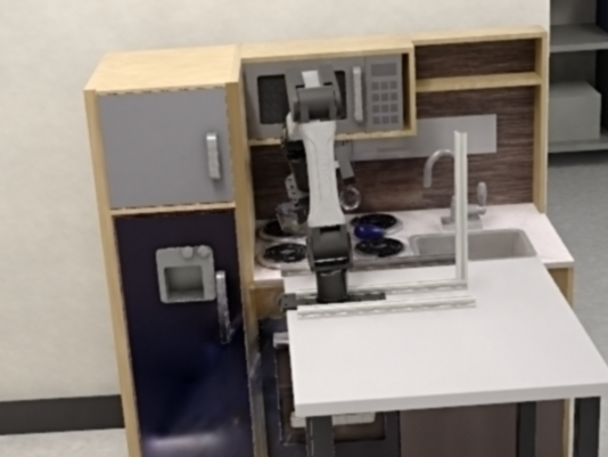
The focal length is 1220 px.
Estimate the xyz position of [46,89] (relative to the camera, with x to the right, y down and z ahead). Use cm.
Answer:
(-61.8, -33.3, 292.1)

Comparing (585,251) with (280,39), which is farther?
(585,251)

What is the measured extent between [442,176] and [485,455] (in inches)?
26.02

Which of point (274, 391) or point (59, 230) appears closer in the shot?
point (274, 391)

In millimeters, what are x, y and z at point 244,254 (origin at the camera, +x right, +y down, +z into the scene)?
(-126, 55, 2566)

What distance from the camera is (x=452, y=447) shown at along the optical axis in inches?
107.69

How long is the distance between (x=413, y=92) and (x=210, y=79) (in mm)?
478

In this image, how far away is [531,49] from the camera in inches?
110.78

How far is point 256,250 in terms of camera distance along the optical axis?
9.014 ft

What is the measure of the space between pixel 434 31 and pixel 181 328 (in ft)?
3.048

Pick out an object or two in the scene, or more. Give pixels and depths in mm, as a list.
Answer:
- freezer door [155,154]: 2487 mm
- dark navy fridge door [170,284]: 2641 mm

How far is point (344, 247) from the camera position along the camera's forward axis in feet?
7.520

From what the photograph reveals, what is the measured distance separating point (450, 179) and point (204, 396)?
0.783m

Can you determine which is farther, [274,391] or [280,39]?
[280,39]

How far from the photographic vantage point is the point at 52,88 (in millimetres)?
2920

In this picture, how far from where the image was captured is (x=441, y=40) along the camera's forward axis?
8.930 ft

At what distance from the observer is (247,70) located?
2662 mm

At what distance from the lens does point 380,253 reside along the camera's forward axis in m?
2.634
